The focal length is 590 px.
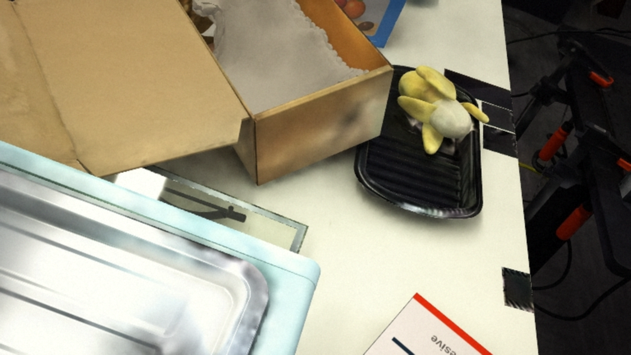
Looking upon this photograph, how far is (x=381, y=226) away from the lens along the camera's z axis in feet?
2.138

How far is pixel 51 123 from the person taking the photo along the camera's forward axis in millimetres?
500

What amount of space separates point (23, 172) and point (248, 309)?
151 mm

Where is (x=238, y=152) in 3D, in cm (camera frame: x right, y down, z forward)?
(-8.4, -2.8, 65.4)

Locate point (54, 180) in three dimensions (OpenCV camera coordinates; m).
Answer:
(-0.148, 0.002, 0.336)

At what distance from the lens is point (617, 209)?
0.852 metres

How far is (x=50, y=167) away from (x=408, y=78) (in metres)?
0.518

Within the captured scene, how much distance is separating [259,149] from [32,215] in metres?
0.288

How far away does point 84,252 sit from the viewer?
1.044ft

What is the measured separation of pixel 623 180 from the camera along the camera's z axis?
0.880 metres

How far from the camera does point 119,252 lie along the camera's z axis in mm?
324

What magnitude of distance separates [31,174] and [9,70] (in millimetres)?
231

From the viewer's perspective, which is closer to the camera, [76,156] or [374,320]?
[76,156]

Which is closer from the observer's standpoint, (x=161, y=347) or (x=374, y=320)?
(x=161, y=347)

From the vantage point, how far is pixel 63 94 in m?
0.529

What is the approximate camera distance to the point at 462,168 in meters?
0.736

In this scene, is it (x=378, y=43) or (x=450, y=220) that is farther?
(x=378, y=43)
